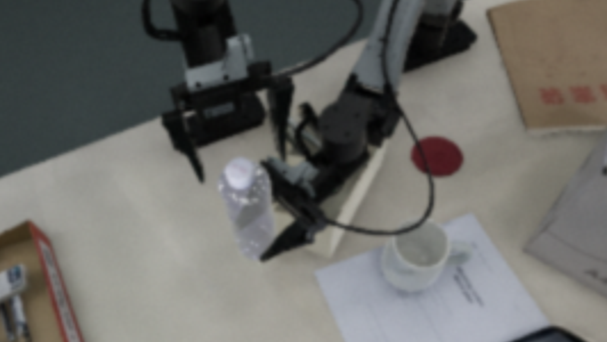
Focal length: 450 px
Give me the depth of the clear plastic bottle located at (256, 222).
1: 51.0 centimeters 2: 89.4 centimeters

1: 51.0 centimeters

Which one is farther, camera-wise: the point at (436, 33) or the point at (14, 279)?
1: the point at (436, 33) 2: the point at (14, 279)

1: the point at (436, 33)

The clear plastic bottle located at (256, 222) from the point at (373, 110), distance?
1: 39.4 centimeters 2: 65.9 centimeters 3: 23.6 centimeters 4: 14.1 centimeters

3: 23.6 centimeters

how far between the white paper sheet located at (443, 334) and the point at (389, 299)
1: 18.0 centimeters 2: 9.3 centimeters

2: 9.3 centimeters

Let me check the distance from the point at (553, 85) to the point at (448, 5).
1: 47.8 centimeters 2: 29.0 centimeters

2: 29.0 centimeters

